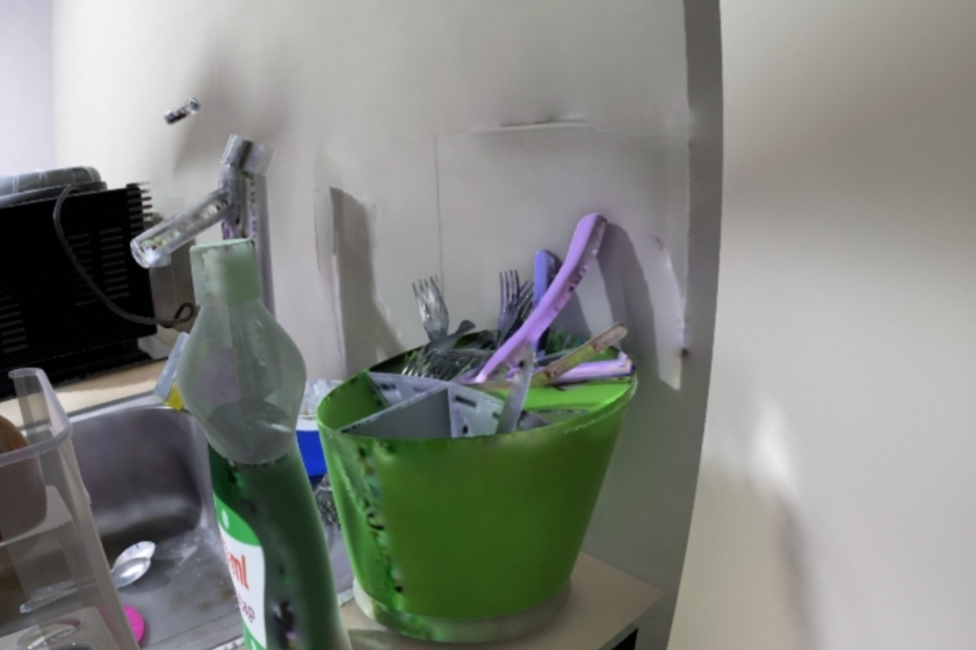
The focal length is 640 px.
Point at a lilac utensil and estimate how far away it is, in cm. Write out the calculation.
Position in the image: (591, 242)
Opposite edges: (495, 379), (603, 216)
Apparent span = sqrt((603 - 495)**2 + (379 - 216)**2) = 196 px
True span ~ 11.5 cm
Depth = focal length * true span / apparent span = 640 * 11.5 / 196 = 37.6 cm
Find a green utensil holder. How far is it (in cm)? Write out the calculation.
Position in the image: (486, 554)
Opposite edges: (332, 492), (598, 494)
Apparent span = sqrt((598 - 332)**2 + (494 - 492)**2) = 266 px
True span ~ 14.8 cm
Depth = focal length * true span / apparent span = 640 * 14.8 / 266 = 35.6 cm
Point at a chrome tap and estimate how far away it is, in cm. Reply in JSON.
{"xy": [243, 198], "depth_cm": 55.2}
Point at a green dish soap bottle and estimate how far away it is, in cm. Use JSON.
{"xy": [276, 586], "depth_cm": 27.4}
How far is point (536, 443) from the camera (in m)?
0.295
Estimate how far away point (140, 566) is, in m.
0.663
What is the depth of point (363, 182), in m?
0.554
